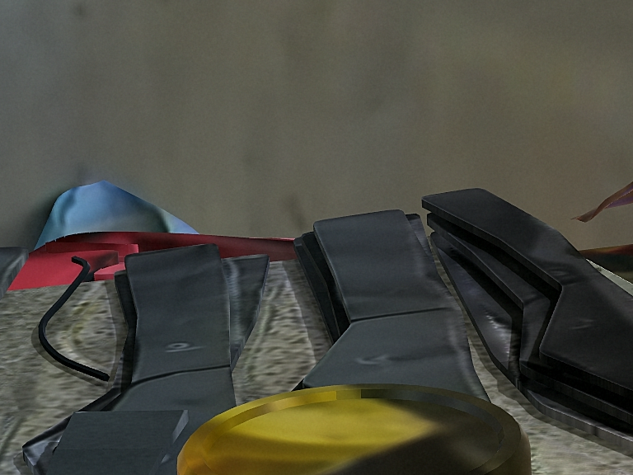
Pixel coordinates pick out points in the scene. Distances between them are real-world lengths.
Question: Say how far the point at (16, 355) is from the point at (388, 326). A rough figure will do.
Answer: 0.11 metres

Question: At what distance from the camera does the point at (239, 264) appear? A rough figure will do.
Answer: 0.93 metres

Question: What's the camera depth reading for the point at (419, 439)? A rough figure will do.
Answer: 0.57 metres

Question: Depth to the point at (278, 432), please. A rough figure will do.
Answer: 0.58 metres

